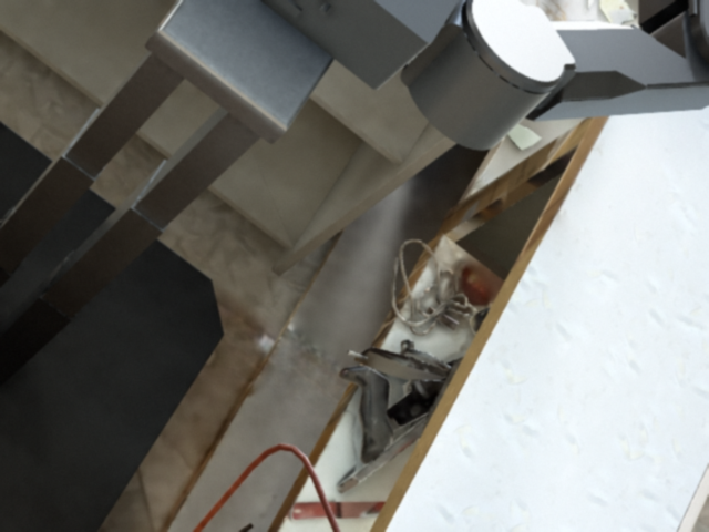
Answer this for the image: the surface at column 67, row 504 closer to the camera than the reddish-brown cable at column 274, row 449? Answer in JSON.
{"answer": false}

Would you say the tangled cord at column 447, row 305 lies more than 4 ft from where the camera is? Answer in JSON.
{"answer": true}

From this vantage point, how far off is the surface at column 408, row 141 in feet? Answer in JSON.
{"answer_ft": 9.5}

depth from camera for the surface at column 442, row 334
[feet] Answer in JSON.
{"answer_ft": 8.5}

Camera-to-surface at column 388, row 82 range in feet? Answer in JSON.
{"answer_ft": 9.5}

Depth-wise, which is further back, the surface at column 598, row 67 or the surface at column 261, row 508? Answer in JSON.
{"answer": "surface at column 261, row 508"}

